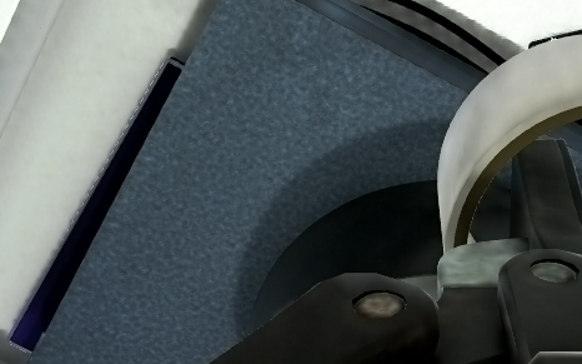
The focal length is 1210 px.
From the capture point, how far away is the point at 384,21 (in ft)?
0.88

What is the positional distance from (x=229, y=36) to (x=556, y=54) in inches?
4.64

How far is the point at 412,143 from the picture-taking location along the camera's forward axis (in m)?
0.27

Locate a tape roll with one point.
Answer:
(500,114)

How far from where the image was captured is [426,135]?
0.27 metres

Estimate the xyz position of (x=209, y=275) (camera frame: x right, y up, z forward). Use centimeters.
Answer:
(-1.9, -2.2, 29.1)

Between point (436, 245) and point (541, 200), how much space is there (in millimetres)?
98

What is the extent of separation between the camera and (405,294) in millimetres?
122

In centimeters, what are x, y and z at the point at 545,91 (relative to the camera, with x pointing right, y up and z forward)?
(3.2, 1.1, 15.2)

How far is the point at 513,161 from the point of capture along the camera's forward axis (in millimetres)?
165

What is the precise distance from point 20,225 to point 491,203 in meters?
0.13

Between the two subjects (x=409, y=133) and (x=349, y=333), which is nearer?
(x=349, y=333)

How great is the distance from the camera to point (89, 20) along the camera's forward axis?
0.30 meters

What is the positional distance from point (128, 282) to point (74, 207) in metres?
0.04

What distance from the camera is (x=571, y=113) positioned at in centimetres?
14.7

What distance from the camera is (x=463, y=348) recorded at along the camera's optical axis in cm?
12.2
